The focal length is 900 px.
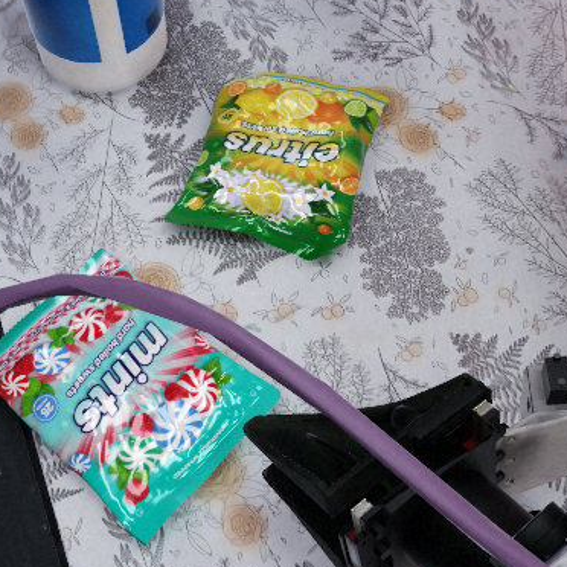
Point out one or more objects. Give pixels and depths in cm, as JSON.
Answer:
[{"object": "teal candy bag", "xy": [151, 441], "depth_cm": 58.5}, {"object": "yellow green candy bag", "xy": [265, 134], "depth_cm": 69.9}]

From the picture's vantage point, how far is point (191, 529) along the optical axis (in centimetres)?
57.4

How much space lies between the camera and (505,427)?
0.461 metres

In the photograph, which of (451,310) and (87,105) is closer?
(451,310)

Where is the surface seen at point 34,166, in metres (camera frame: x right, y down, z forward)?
(-0.197, -0.092, 0.709)

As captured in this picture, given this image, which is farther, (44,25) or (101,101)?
(101,101)

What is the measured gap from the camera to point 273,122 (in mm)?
703

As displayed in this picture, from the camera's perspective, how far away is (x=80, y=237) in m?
0.679

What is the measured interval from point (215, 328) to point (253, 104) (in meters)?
0.505

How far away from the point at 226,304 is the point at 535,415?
0.843 ft

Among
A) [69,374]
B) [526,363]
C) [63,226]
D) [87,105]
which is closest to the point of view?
[69,374]

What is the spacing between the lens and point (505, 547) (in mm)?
224

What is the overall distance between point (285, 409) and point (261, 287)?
9.6 centimetres

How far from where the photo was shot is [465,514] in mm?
222

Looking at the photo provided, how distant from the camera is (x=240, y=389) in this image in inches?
24.02

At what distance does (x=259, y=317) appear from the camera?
64.9 cm

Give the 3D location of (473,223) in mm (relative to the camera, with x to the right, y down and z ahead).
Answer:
(141, -44, 689)

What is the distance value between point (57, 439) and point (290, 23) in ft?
1.345
